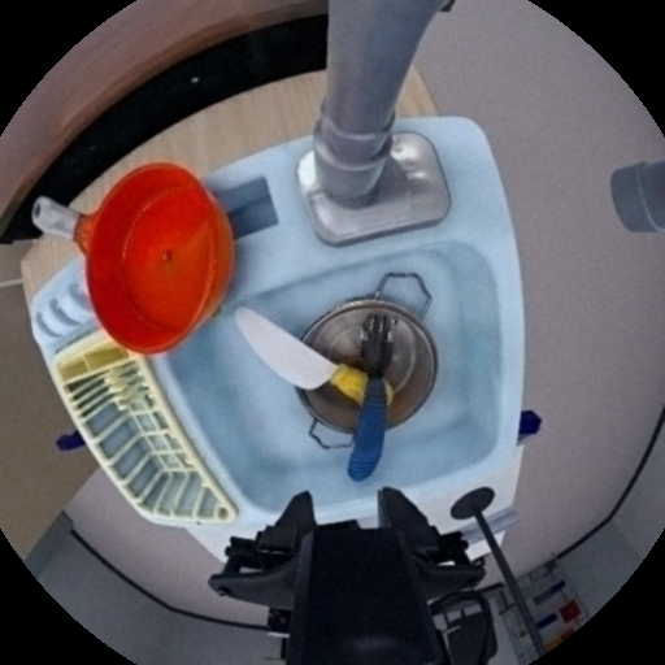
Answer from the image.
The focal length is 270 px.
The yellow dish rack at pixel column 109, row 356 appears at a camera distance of 0.16m.
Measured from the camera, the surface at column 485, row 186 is 0.12m away.
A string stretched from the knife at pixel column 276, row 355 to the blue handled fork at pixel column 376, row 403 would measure 0.07m.
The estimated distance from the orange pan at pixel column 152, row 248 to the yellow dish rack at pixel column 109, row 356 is 0.11m.
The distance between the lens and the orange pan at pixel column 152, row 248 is 0.12m.
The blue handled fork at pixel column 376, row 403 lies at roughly 0.17m from the camera.
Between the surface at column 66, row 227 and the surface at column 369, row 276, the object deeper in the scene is the surface at column 369, row 276.
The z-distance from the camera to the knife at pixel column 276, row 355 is 0.16m.
